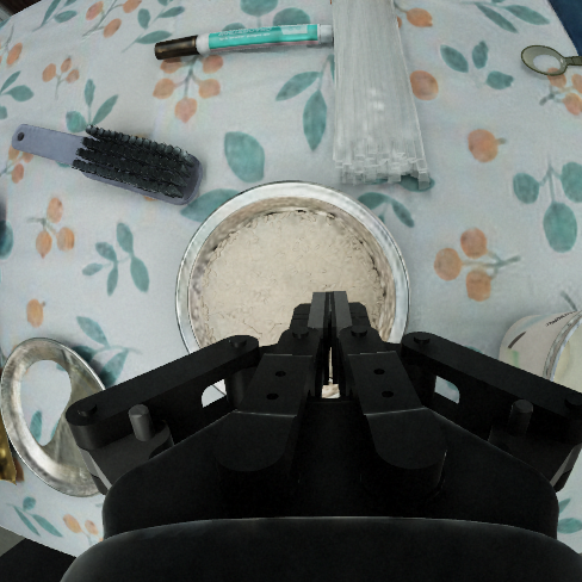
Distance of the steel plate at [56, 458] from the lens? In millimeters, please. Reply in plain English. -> The steel plate at [56, 458] sits 278 mm from the camera.
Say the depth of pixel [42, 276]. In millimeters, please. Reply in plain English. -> The image puts pixel [42, 276] at a depth of 275 mm.
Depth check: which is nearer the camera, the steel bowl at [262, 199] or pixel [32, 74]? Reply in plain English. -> Weighing the steel bowl at [262, 199] against pixel [32, 74] for camera distance, the nearer is the steel bowl at [262, 199].
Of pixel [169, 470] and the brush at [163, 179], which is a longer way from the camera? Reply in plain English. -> Given pixel [169, 470] and the brush at [163, 179], the farther one from the lens is the brush at [163, 179].
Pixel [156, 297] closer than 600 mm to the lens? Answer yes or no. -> yes
